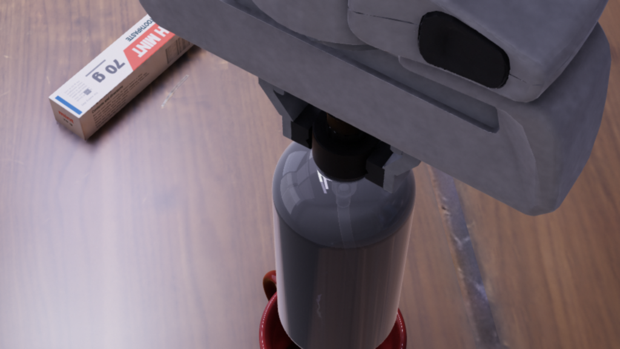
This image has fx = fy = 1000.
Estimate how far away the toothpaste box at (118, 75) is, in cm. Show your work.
True size ≈ 4.4 cm
Edges: (99, 54), (136, 95)
Size in pixels = √((136 - 99)² + (95 - 54)²) = 55 px
Distance from the camera = focal length × true size / size in pixels = 1000 × 4.4 / 55 = 80.0 cm
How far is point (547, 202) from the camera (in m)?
0.365
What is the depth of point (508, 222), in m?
0.751
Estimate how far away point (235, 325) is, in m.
0.699
